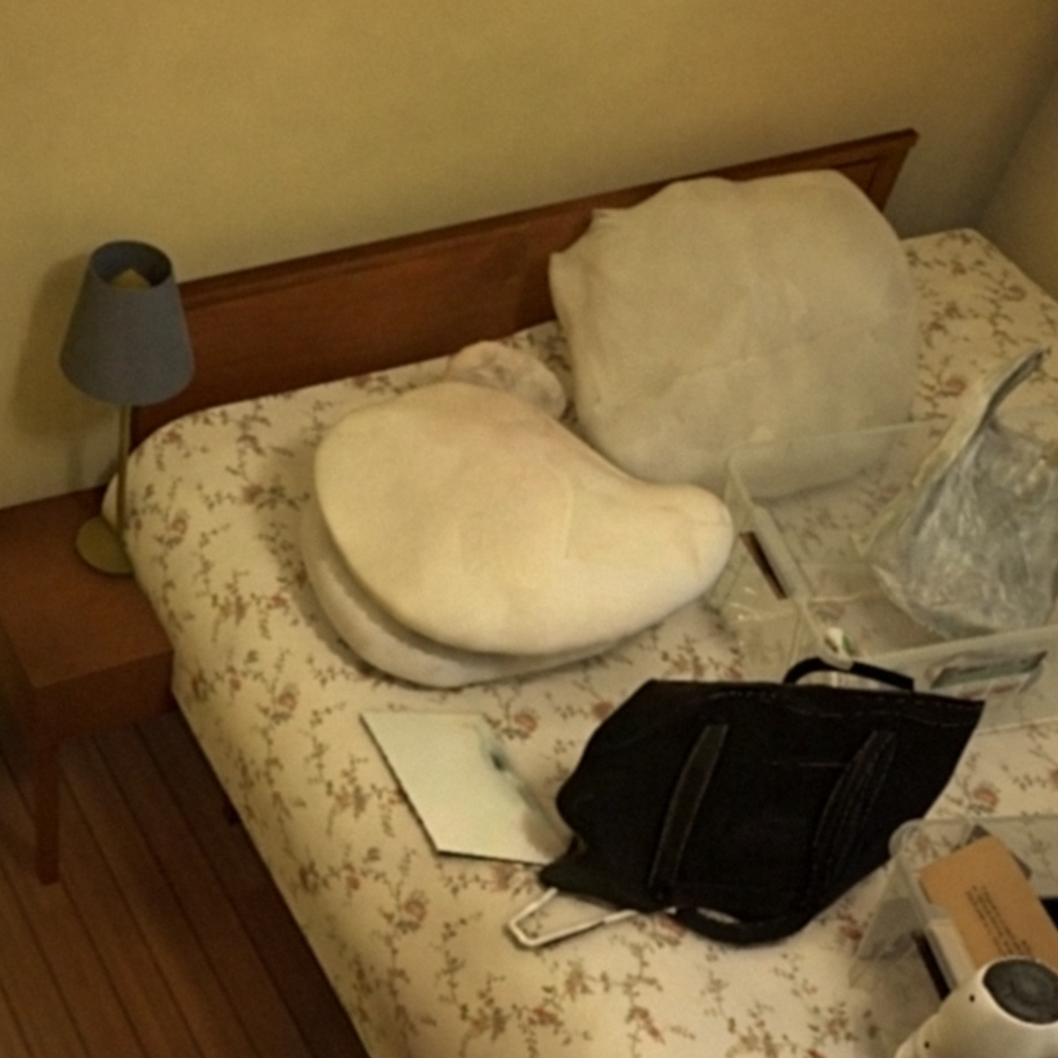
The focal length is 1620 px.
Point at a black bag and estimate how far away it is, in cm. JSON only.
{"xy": [731, 826], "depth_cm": 192.2}
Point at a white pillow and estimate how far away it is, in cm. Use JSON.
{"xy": [448, 553], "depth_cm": 206.0}
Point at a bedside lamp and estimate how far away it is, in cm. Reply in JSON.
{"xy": [120, 318], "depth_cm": 209.5}
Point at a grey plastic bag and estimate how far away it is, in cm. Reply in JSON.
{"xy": [955, 540], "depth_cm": 221.8}
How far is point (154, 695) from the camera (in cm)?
246.6
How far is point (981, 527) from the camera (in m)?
2.218
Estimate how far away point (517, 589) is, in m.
2.051
